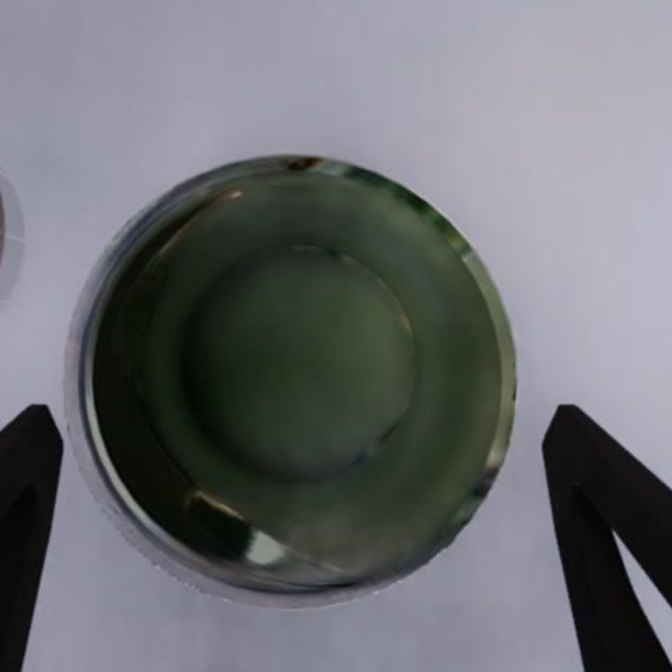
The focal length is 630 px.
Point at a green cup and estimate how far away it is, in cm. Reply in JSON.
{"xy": [265, 373], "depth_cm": 18.0}
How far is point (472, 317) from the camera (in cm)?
11.4
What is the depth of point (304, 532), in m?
0.134
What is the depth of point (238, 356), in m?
0.179
